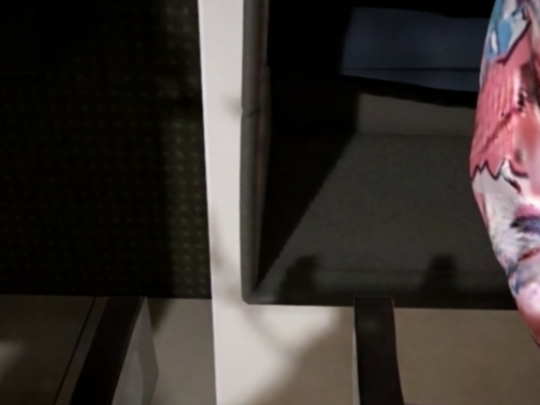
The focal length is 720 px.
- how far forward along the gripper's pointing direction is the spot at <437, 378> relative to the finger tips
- About 224 millimetres
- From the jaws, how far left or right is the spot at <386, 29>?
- Right: 42 millimetres
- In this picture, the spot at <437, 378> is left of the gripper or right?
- Right
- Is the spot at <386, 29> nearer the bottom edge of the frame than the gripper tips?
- No
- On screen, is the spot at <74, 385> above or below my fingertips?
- Below
